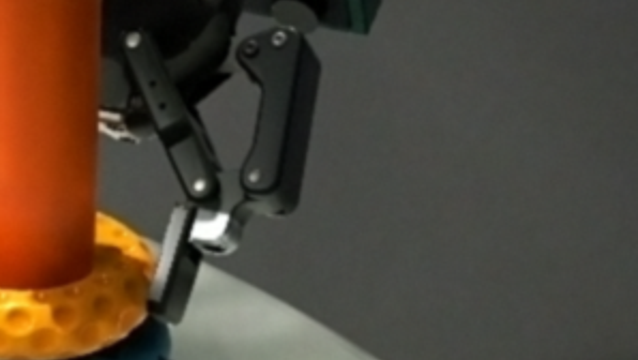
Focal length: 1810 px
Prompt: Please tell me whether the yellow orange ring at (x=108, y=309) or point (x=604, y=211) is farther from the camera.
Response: point (x=604, y=211)

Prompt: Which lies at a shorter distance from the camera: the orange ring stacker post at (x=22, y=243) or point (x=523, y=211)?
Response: the orange ring stacker post at (x=22, y=243)

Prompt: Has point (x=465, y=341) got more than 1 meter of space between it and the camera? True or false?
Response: true

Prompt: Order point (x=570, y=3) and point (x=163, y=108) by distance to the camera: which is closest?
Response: point (x=163, y=108)

